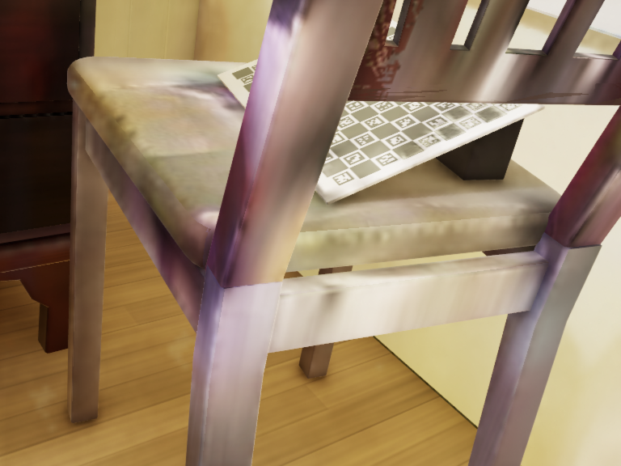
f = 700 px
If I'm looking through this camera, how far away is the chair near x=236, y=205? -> 40.2 cm
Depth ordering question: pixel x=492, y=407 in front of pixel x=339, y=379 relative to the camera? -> yep
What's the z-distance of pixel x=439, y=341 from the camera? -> 106.4 cm
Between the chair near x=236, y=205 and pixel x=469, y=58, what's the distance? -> 15.9 cm
